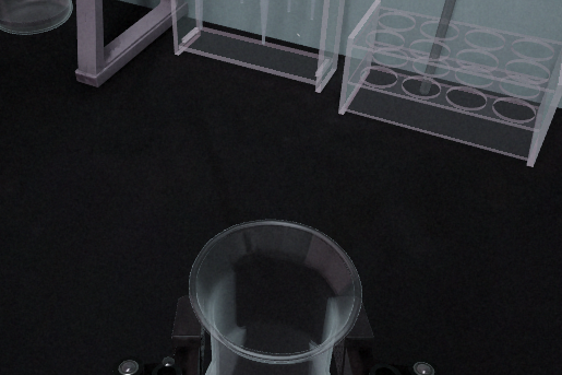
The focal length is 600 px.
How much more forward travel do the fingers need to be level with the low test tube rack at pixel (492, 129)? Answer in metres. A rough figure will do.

around 0.31 metres

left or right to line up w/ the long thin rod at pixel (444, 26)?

right

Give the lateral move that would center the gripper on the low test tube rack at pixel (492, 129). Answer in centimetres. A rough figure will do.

right: 20 centimetres

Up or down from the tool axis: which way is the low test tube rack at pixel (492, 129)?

down

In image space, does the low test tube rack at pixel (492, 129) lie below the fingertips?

no

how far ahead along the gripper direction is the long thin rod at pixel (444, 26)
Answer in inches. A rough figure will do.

around 14 inches

